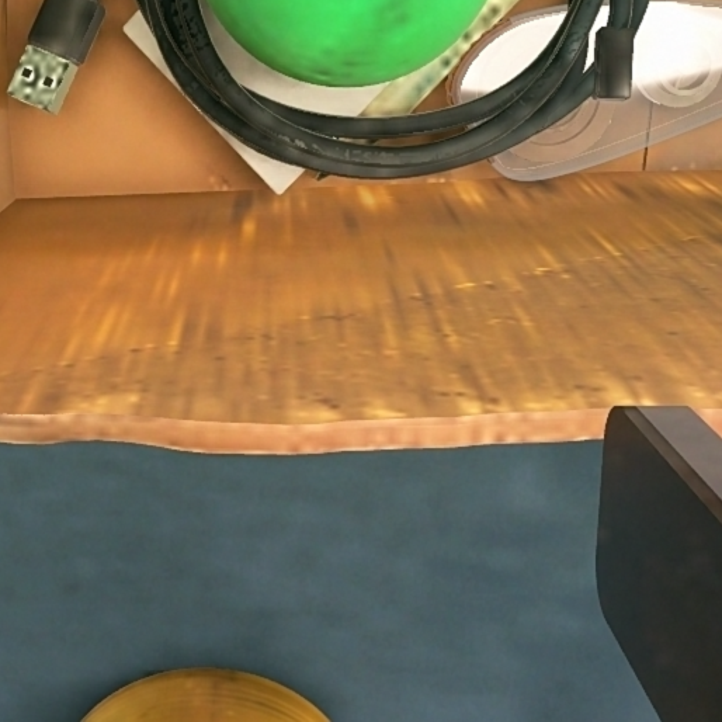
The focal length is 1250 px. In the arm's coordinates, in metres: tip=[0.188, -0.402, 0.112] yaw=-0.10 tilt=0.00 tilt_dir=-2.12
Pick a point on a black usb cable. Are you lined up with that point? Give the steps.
Black usb cable: pixel (62, 52)
Where the gripper would land: (263, 256)
Gap right in the image ≈ -0.045 m
Gap up in the image ≈ 0.037 m
Image right, in the arm's axes = (cos(yaw), sin(yaw)) = (cos(-0.10), sin(-0.10)) = (0.995, -0.100)
Image up, in the arm's axes = (-sin(yaw), cos(yaw)) = (0.100, 0.995)
Move = gap right * image right + gap up * image up = -0.045 * (0.995, -0.100) + 0.037 * (0.100, 0.995) = (-0.041, 0.041) m
New position = tip + move = (0.188, -0.402) + (-0.041, 0.041) = (0.147, -0.361) m
Length of the move = sqrt((-0.041)^2 + 0.041^2) = 0.058 m
Lined up (within 0.02 m)? 0.058 >= 0.02, so no
